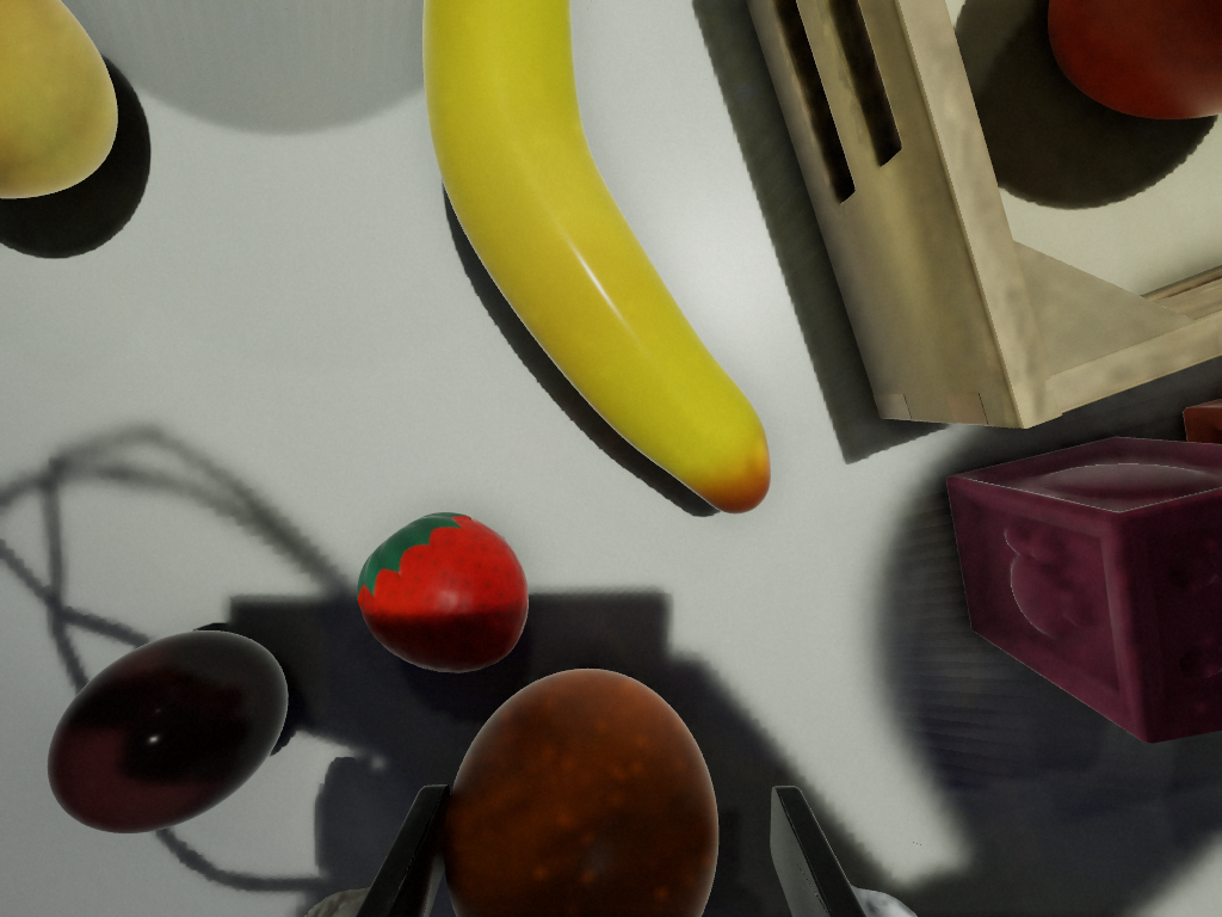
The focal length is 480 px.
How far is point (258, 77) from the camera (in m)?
0.141
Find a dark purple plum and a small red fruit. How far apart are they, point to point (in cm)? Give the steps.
Dark purple plum: at (111, 763), depth ≈ 11.6 cm
Small red fruit: at (425, 572), depth ≈ 11.7 cm
Offset in the image plane ≈ 8.8 cm
Depth offset = 11.7 - 11.6 = 0.1 cm
Total distance = sqrt(offset in the image plane^2 + depth offset^2) = sqrt(8.8^2 + 0.1^2) = 8.8 cm
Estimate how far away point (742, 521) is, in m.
0.154
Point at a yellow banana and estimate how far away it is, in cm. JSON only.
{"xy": [574, 241], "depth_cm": 10.5}
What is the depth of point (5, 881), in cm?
17.8
